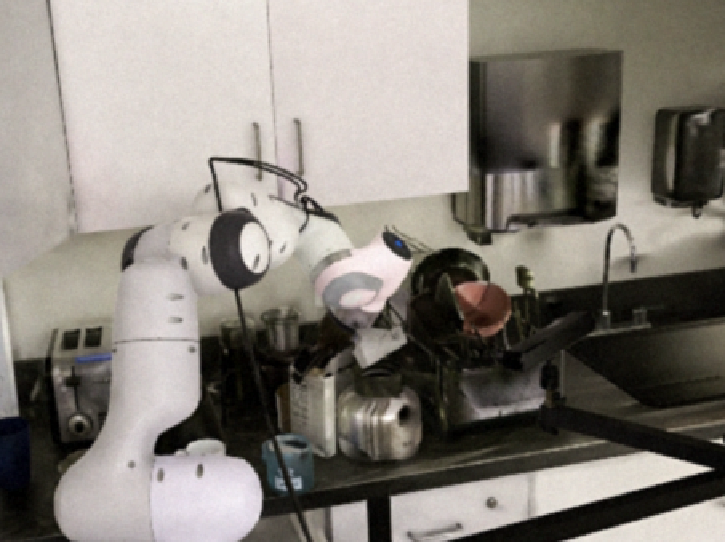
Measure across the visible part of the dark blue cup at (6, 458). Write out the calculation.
Physical size ≈ 13.8 cm
Endpoints: (6, 417), (6, 490)
Size in pixels = 490 − 417 = 73 px
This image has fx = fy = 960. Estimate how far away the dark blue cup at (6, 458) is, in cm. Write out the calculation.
Distance = focal length × physical size / size in pixels = 960 × 13.8 / 73 = 181.5 cm
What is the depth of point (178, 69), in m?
1.767
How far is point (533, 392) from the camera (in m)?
1.884
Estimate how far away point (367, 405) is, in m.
1.815
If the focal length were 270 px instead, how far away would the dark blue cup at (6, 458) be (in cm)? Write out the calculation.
Distance = focal length × physical size / size in pixels = 270 × 13.8 / 73 = 51.0 cm
